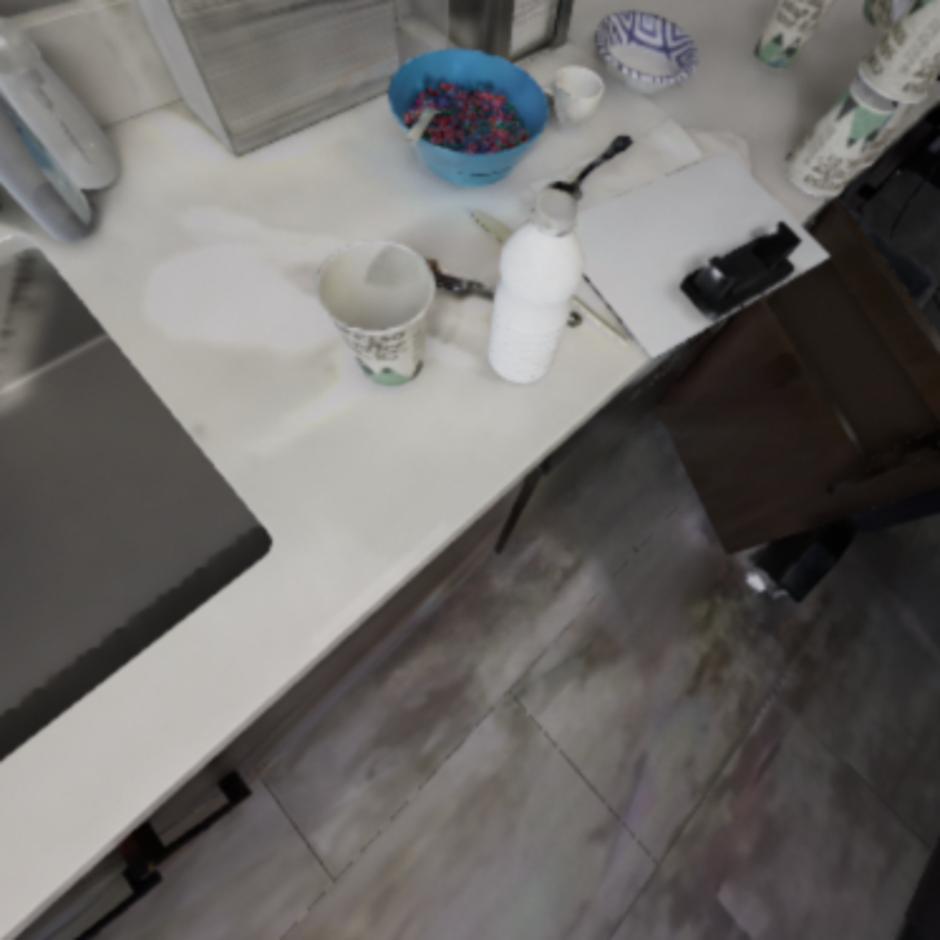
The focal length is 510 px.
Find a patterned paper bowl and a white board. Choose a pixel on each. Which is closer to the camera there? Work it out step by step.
Patterned paper bowl: pixel (661, 59), depth ≈ 75.8 cm
White board: pixel (716, 215), depth ≈ 63.4 cm
Comparison: 63.4 < 75.8
Answer: white board
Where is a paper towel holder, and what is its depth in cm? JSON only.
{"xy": [210, 41], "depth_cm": 46.9}
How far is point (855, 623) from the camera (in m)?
1.351
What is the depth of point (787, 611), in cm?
133.7
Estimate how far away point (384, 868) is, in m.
1.006
